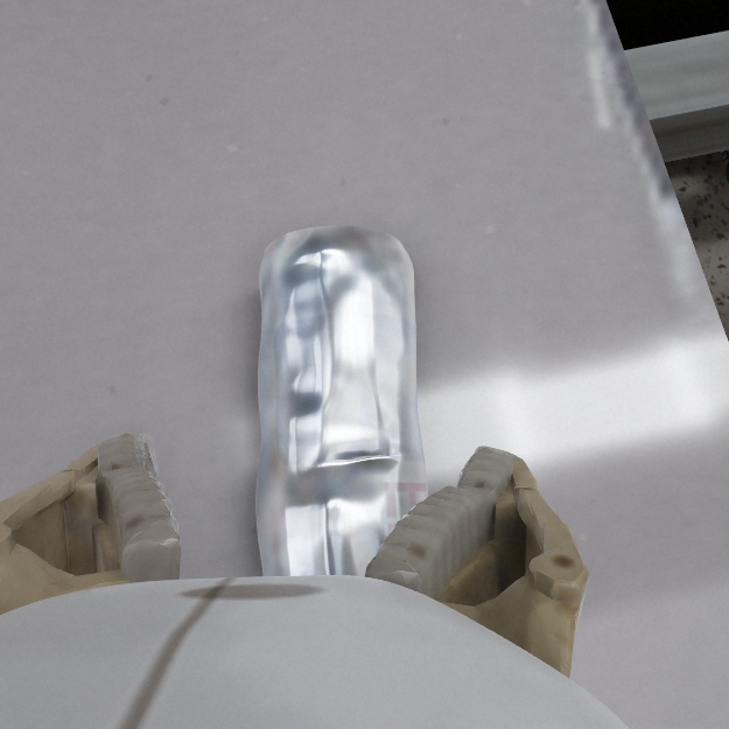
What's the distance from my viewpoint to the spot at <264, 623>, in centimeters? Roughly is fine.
6 centimeters or so.

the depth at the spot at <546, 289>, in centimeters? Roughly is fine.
It's roughly 26 centimeters from the lens.

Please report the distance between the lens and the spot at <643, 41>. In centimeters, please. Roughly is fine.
The spot at <643, 41> sits about 78 centimeters away.

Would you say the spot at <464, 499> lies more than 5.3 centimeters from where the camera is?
yes

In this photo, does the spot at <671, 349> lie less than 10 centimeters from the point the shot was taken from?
no

